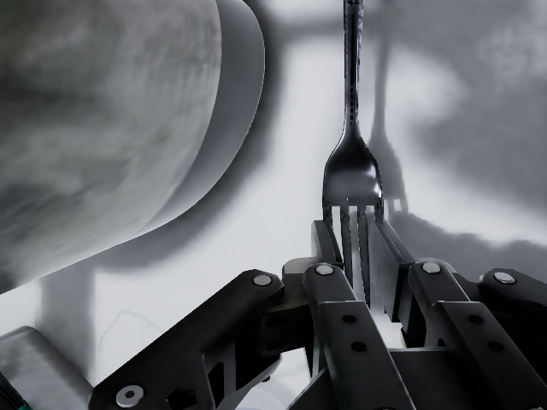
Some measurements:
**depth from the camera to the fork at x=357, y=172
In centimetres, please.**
Approx. 16.3 centimetres

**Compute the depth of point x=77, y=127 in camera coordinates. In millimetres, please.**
Approx. 121 millimetres

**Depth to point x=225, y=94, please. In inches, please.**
Approx. 7.2 inches

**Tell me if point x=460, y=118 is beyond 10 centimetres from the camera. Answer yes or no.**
Yes

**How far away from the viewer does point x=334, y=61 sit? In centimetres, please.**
Approx. 19.2 centimetres

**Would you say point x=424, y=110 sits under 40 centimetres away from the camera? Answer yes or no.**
Yes

